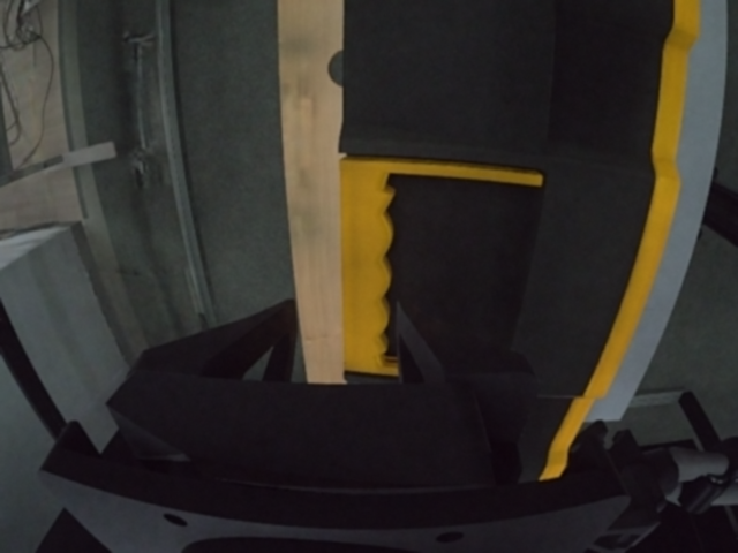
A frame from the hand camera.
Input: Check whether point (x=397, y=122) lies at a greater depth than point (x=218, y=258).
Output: no
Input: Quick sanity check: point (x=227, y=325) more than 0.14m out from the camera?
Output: no
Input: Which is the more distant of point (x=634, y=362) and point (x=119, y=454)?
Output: point (x=119, y=454)
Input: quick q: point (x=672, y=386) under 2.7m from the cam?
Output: yes
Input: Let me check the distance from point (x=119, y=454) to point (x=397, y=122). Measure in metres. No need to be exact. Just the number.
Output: 1.30
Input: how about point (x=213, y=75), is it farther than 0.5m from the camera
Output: yes
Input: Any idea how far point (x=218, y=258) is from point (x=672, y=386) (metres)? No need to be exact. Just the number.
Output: 1.97
